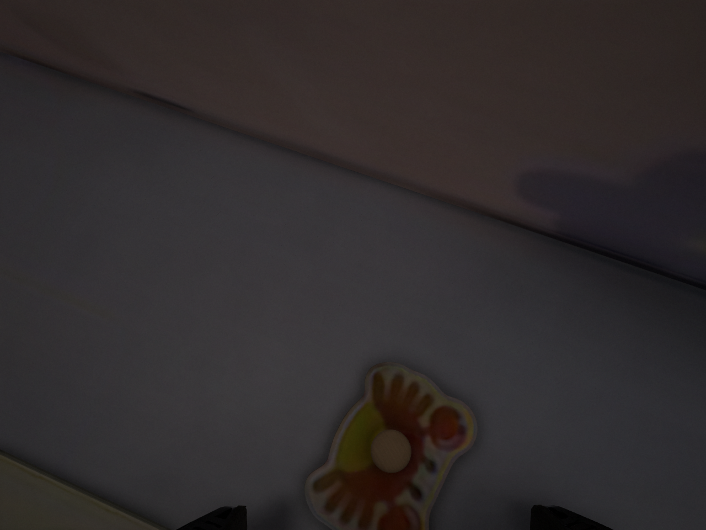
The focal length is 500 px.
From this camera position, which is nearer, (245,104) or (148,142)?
(245,104)

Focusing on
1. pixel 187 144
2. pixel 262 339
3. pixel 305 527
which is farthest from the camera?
pixel 187 144

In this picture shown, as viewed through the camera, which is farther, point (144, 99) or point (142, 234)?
point (144, 99)

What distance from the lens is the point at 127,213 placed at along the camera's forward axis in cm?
20.4

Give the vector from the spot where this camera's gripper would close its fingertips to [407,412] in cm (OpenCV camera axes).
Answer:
(1.0, -1.0, 4.2)

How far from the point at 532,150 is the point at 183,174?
140 millimetres

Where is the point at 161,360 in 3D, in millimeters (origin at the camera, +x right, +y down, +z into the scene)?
(-71, 35, 183)

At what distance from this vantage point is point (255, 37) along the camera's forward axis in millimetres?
137

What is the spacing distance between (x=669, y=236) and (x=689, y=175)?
4.3 cm

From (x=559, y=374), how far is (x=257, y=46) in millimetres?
150

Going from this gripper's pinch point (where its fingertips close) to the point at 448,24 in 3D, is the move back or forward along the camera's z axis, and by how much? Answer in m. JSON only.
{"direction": "back", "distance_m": 0.025}

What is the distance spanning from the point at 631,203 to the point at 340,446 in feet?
0.40

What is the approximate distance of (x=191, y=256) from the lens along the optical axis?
198mm

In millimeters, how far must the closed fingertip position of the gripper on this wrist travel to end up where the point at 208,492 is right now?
71

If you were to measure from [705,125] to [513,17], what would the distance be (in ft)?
0.17

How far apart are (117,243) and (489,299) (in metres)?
0.15

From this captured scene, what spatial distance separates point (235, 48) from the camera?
5.82 inches

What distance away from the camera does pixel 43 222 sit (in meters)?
0.20

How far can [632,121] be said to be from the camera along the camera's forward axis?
0.382 feet

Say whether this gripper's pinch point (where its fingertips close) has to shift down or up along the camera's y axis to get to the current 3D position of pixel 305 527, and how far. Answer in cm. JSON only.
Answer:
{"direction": "down", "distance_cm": 2.6}

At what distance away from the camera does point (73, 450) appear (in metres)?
0.17

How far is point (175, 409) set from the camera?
17.7cm

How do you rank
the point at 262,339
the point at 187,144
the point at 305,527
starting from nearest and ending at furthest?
the point at 305,527, the point at 262,339, the point at 187,144

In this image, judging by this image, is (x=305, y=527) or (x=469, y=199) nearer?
(x=305, y=527)

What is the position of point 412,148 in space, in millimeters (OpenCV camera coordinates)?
(21, -41, 172)

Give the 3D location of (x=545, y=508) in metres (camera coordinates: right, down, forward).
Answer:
(0.045, 0.057, 0.117)

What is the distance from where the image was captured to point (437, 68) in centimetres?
12.3
